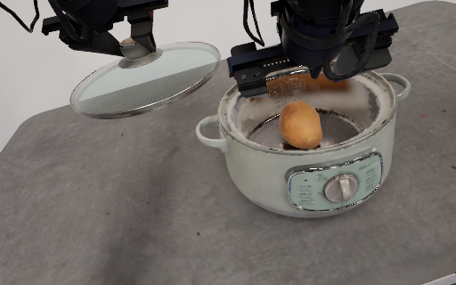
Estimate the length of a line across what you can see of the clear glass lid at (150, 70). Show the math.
Physical size ≈ 23.1 cm
Edge pixels: (70, 97), (217, 48)
Size in pixels = √((217 - 70)² + (97 - 48)²) = 155 px
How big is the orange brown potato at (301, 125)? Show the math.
Physical size ≈ 6.0 cm
Edge pixels: (279, 125), (320, 125)
Size in pixels = 320 - 279 = 41 px
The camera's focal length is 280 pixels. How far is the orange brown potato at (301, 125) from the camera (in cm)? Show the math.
Distance = focal length × physical size / size in pixels = 280 × 6.0 / 41 = 41.0 cm
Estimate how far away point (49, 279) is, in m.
0.414
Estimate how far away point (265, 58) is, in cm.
28.1
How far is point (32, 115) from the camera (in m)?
0.893
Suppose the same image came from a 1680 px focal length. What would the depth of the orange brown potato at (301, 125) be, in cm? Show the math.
Distance = focal length × physical size / size in pixels = 1680 × 6.0 / 41 = 245.9 cm
